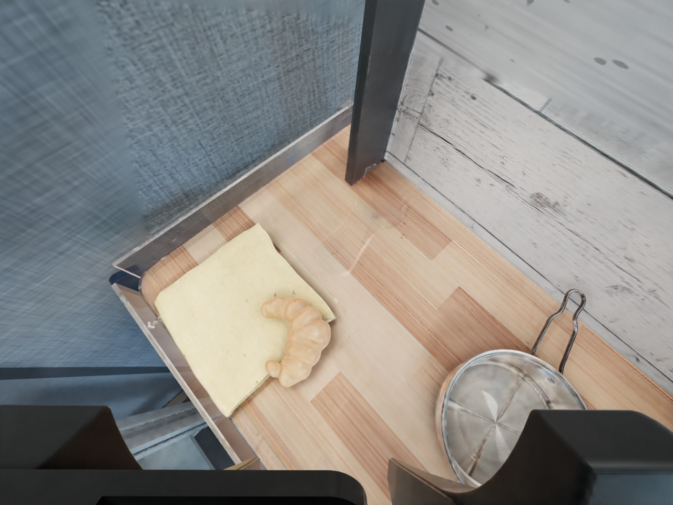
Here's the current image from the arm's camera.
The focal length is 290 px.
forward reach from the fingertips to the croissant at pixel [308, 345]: 7 cm
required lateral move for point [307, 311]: left
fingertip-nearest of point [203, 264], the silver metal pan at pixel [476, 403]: the silver metal pan at pixel [476, 403]
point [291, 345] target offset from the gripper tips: left 2 cm; up 2 cm; forward 8 cm
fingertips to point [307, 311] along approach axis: 9 cm
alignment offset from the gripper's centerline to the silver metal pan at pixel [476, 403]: right 11 cm; down 3 cm
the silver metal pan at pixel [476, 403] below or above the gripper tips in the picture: above
